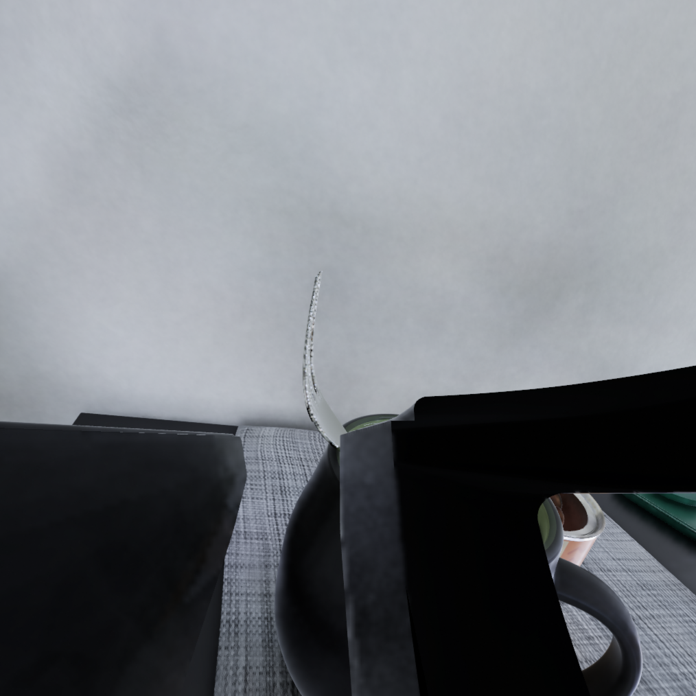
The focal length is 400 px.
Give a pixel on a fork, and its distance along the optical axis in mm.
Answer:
[328, 425], 147 mm

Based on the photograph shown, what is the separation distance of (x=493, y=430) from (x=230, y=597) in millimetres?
216

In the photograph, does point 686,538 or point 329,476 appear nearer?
point 329,476

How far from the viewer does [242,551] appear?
8.82 inches

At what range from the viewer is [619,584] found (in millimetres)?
277

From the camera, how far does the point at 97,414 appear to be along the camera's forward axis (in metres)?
0.315

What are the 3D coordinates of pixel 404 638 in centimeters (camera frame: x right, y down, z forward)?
(0.2, 1.2, 1.6)

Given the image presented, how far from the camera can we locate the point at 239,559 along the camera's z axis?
0.219m

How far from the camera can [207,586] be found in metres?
0.061

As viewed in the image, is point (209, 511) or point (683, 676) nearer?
point (209, 511)

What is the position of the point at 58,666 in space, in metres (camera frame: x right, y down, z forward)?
(-0.023, 0.025, 0.030)

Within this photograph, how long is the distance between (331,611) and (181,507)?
0.322 ft

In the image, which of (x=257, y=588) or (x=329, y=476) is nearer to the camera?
(x=329, y=476)

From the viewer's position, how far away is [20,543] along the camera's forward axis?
0.086ft

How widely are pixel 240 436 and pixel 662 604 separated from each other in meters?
0.322

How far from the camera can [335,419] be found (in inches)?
6.16

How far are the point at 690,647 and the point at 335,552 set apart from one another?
0.266m

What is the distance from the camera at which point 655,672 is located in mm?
218
